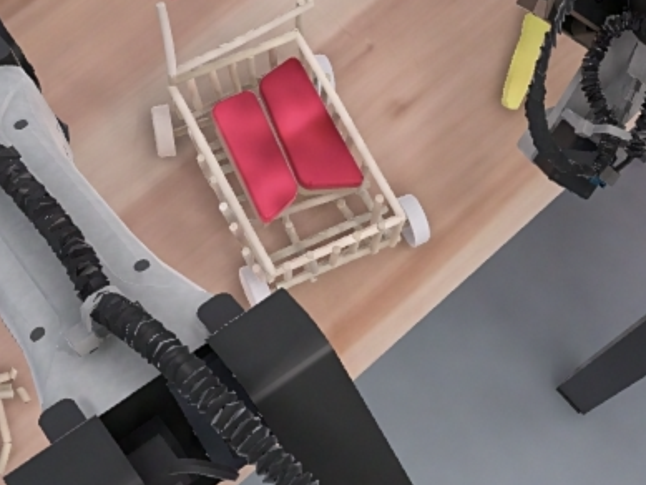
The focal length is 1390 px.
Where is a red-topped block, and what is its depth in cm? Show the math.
Location: (306, 118)
Edges: (269, 71), (335, 192)
Size in the image = √((335 - 269)² + (192 - 71)²) = 138 px
Physical size ≈ 7.9 cm
Distance = focal length × physical size / size in the image = 1390 × 7.9 / 138 = 79.6 cm
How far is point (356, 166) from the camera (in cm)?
78.7
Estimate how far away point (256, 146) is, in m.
0.79
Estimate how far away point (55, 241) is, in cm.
40.6
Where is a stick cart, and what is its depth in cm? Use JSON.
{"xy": [409, 221], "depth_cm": 83.9}
